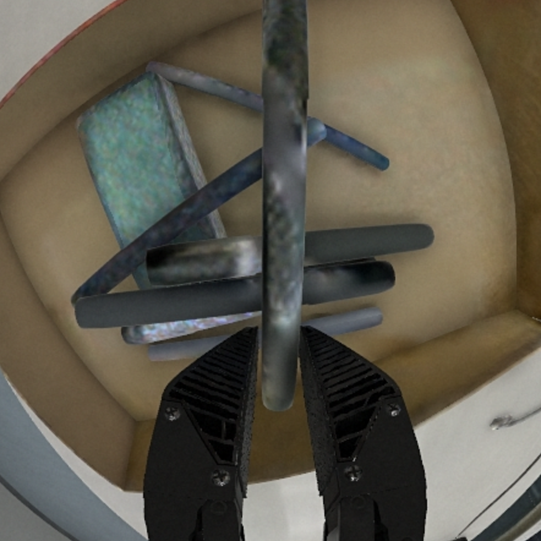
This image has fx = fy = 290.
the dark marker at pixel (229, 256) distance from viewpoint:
11 cm.
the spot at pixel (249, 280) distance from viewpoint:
12 cm.
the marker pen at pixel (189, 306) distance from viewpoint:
11 cm.
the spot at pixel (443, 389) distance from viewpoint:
14 cm.
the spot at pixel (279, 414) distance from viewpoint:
17 cm.
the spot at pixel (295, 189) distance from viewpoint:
9 cm.
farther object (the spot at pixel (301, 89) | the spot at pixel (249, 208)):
The spot at pixel (249, 208).
